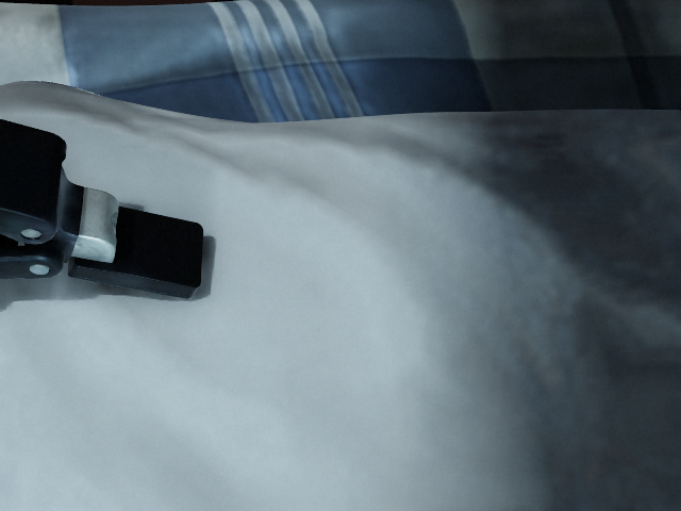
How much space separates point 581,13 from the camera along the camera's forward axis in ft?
1.897

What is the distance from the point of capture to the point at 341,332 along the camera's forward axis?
1.278 feet

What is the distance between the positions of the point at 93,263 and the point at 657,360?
0.516 ft

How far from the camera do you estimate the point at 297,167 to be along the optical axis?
1.397ft

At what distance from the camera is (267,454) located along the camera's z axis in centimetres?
37.0

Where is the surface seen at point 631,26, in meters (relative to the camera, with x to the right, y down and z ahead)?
(0.123, -0.097, 0.577)

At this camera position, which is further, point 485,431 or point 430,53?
point 430,53

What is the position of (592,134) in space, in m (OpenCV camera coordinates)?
(0.081, -0.039, 0.440)

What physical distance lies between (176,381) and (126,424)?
1.8cm

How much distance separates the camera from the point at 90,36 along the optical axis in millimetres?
546

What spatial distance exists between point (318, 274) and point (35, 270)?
0.082 m

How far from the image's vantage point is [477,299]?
1.297 feet

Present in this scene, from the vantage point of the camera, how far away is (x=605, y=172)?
423 mm

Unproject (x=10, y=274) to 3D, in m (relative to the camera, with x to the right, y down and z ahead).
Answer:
(-0.090, 0.005, 0.371)

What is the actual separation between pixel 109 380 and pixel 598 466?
135 millimetres

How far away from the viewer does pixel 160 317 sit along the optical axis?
38.9 centimetres

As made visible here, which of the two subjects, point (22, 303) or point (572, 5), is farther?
point (572, 5)

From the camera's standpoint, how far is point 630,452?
0.363 meters

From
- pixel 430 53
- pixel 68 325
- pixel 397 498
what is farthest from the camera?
pixel 430 53

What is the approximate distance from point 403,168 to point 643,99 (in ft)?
0.551

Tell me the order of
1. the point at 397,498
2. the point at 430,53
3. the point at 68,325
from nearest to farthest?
the point at 397,498 < the point at 68,325 < the point at 430,53

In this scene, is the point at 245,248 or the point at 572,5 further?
the point at 572,5

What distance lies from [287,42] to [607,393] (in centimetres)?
23.0
